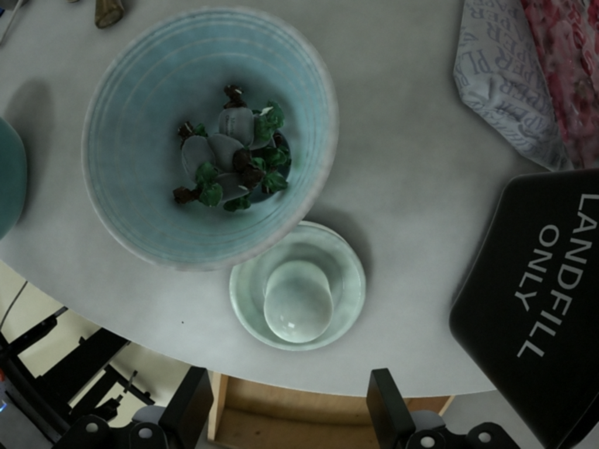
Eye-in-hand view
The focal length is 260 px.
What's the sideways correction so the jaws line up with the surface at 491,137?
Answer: 7 inches right
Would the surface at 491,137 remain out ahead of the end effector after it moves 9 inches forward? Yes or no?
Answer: no
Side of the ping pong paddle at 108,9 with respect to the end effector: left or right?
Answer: left
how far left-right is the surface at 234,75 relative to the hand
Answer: 1 inch left
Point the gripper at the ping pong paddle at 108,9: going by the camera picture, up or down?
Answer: up
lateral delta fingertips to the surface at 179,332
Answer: 4 inches left
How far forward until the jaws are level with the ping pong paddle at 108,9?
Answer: 3 inches
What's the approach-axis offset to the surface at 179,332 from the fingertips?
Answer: 4 inches
